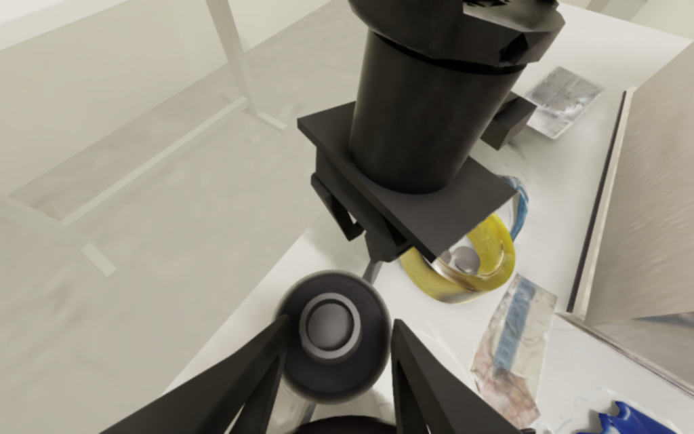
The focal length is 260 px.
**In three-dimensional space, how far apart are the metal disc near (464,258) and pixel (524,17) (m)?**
0.223 meters

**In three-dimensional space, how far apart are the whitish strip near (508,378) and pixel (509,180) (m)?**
0.210 meters

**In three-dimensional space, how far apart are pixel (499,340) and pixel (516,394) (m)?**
0.039 meters

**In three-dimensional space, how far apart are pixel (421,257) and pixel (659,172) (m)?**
0.252 meters

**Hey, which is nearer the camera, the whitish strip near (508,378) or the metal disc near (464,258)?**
the whitish strip

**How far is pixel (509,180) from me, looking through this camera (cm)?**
30.6 centimeters

